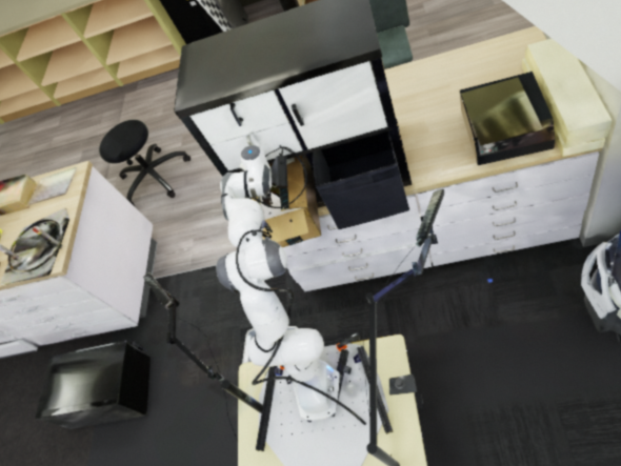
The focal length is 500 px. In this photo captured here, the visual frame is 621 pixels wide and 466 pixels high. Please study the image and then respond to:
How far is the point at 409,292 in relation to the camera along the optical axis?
293.3 cm

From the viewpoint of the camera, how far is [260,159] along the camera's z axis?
1771 mm

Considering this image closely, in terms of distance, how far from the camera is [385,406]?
1830 millimetres

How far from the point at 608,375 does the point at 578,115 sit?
1260mm

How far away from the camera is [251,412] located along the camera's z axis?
1989 mm

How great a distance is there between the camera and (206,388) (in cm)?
301.2

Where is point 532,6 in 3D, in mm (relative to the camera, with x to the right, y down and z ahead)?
(679, -694, 1539)

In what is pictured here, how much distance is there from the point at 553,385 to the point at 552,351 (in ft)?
0.554

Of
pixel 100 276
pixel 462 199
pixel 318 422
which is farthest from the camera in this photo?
pixel 100 276

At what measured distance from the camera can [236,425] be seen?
2.835 meters

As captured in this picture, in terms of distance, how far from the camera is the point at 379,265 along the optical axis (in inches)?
109.66

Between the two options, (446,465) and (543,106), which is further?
(446,465)

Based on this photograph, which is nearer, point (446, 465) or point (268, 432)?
point (268, 432)

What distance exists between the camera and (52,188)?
3.067 meters

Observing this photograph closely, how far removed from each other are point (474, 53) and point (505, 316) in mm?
1391

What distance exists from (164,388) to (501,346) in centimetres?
198.1

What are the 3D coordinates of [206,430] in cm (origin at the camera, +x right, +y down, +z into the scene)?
(-58.9, 112.5, 287.3)
